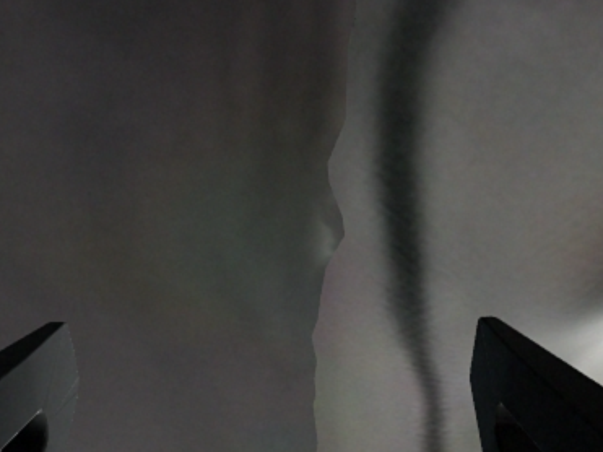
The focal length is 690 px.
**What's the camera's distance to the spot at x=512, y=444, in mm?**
approximately 105 mm

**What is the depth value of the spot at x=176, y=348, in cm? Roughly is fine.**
approximately 18 cm

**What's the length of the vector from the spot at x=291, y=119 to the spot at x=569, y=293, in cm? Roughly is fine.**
approximately 8 cm

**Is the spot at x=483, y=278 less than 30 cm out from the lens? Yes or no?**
yes

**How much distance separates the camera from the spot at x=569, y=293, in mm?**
approximately 155 mm

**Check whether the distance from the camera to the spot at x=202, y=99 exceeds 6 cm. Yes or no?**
yes

